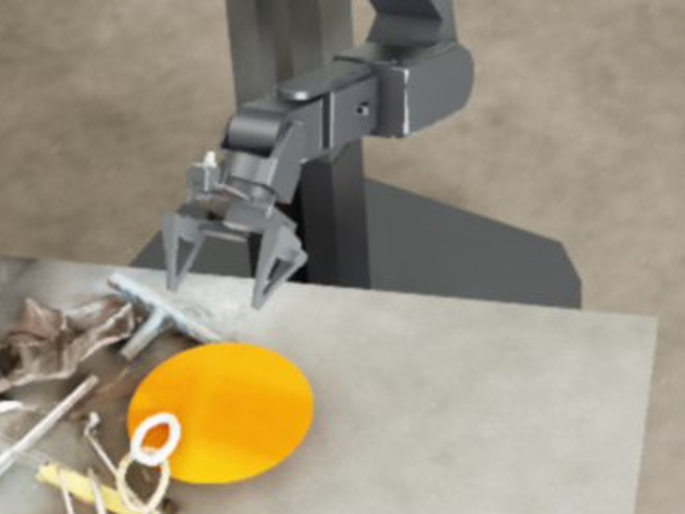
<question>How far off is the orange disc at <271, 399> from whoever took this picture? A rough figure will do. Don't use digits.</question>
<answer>Eight feet.</answer>
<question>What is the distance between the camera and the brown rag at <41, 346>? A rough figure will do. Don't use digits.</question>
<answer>Eight feet.</answer>
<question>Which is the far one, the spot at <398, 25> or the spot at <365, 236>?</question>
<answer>The spot at <365, 236>.</answer>
